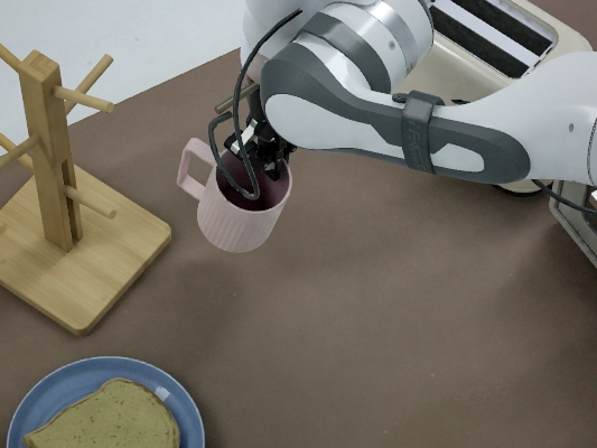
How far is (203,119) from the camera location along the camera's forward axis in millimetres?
2413

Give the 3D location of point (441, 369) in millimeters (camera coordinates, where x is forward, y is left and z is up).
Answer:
(2251, -149, -150)

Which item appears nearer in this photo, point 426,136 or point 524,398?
point 426,136

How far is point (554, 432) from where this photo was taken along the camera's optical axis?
2.214m

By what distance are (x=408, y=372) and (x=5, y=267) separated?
439 millimetres

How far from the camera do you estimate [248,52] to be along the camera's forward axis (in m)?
2.018

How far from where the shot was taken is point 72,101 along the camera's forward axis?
2045mm

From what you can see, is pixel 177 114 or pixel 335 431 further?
pixel 177 114

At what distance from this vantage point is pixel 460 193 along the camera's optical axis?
93.13 inches

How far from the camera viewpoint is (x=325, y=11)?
1924mm

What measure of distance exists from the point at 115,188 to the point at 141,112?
104 mm

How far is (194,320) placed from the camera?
2277mm

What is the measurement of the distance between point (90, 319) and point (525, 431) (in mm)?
465

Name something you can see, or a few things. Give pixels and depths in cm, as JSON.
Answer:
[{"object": "wooden mug rack", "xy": [61, 218], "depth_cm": 224.3}]

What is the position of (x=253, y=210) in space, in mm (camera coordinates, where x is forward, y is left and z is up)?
(2257, 47, 15)

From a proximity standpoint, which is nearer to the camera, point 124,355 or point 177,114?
point 124,355

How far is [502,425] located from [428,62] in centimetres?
39.0

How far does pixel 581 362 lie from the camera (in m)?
2.257
